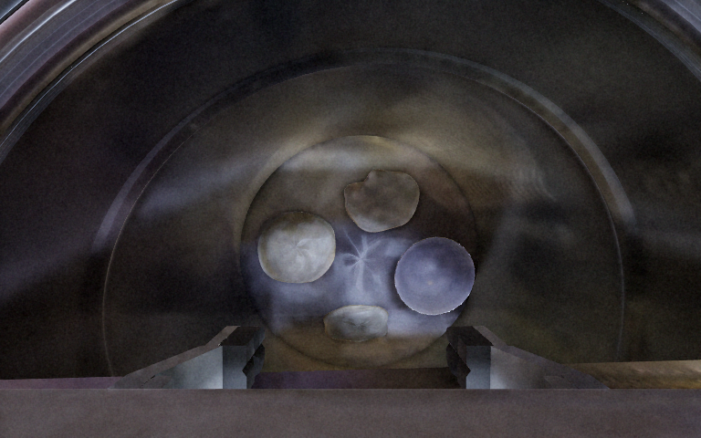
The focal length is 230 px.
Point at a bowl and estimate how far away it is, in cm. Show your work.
Position in the image: (447, 275)
Endpoints: (394, 276), (475, 276)
Size in pixels = 475 − 394 = 81 px
Physical size ≈ 14.5 cm
Depth = focal length × physical size ÷ size in pixels = 230 × 14.5 ÷ 81 = 41.2 cm
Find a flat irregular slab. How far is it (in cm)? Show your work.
Position in the image: (373, 208)
Endpoints: (346, 208), (418, 190)
Size in pixels = √((418 − 346)² + (208 − 190)²) = 74 px
Physical size ≈ 13.9 cm
Depth = focal length × physical size ÷ size in pixels = 230 × 13.9 ÷ 74 = 43.2 cm
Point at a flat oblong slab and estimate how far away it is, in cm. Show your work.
Position in the image: (359, 318)
Endpoints: (324, 323), (386, 323)
Size in pixels = 386 − 324 = 62 px
Physical size ≈ 12.4 cm
Depth = focal length × physical size ÷ size in pixels = 230 × 12.4 ÷ 62 = 46.0 cm
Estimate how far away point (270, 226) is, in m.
0.436
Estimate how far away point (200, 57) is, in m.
0.126
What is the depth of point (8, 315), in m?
0.137
